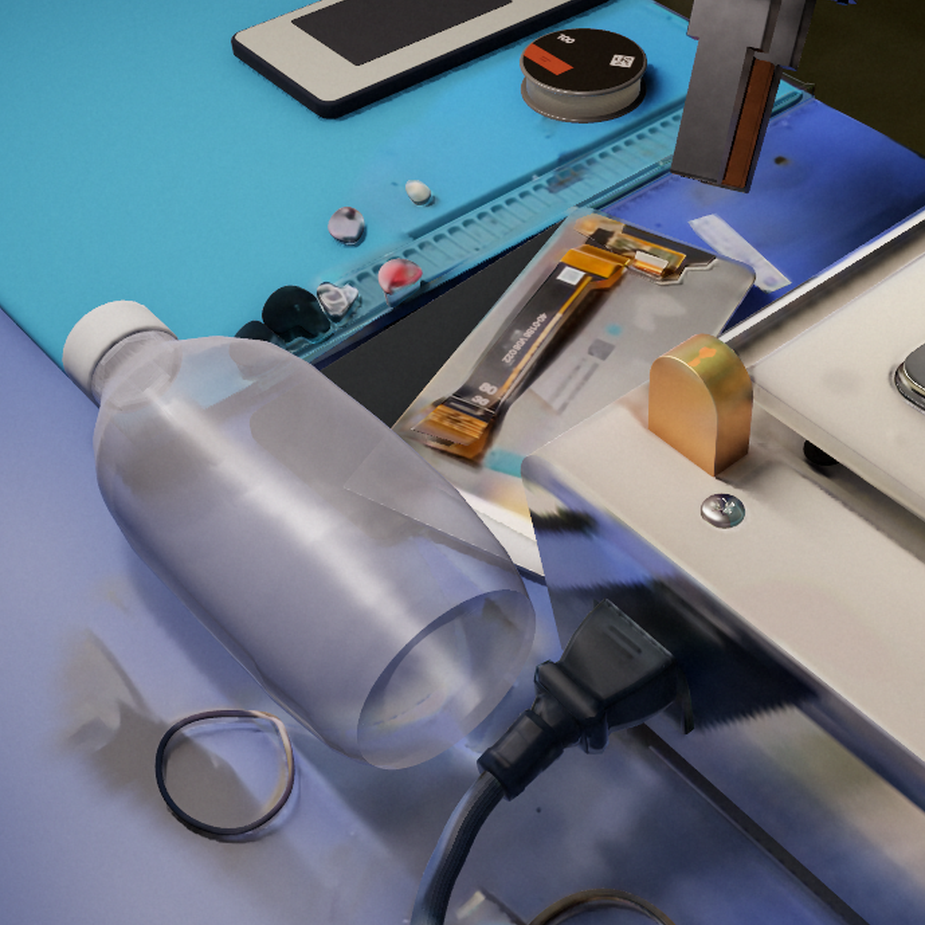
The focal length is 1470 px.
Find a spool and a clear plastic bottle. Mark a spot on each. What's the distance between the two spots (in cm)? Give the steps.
Spool: at (572, 81), depth ≈ 56.3 cm
Clear plastic bottle: at (302, 465), depth ≈ 35.4 cm
Gap in the image plane ≈ 14.8 cm
Depth gap = 56.3 − 35.4 = 20.9 cm
Total distance = √(gap in the image plane² + depth gap²) = √(14.8² + 20.9²) = 25.6 cm
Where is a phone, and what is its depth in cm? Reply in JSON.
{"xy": [349, 75], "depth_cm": 57.5}
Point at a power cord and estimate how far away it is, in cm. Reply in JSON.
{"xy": [575, 712], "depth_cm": 31.1}
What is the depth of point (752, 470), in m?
0.31
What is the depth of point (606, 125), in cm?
56.6
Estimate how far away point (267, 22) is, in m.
0.60
